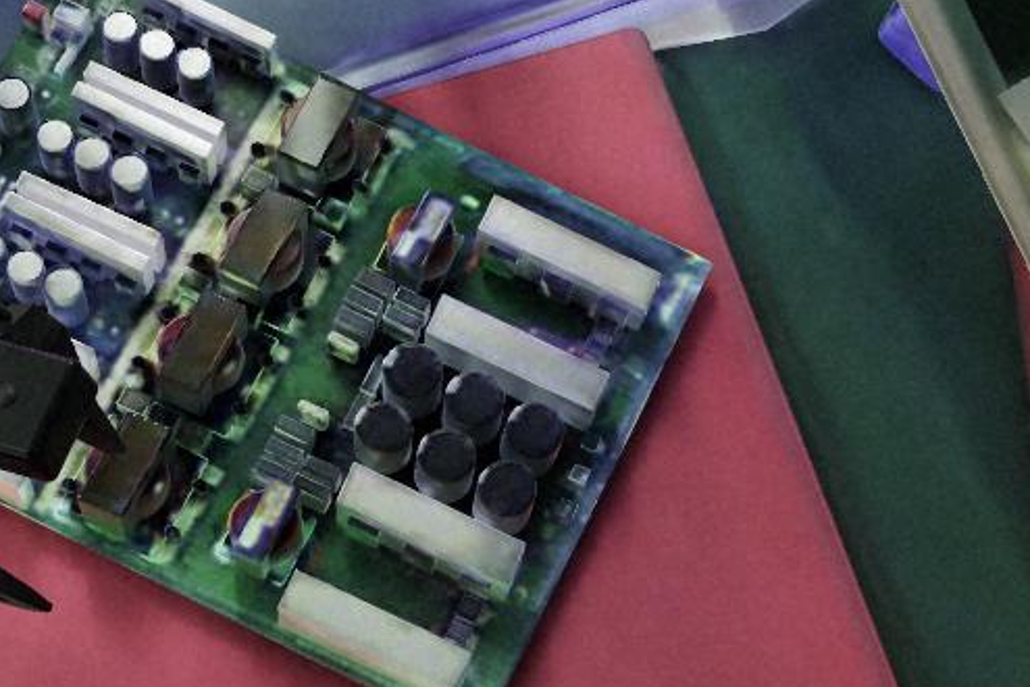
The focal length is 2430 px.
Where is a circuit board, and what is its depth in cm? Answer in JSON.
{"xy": [354, 434], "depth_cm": 110.2}
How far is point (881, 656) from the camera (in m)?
1.142
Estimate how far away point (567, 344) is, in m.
1.152
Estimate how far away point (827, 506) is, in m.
1.163
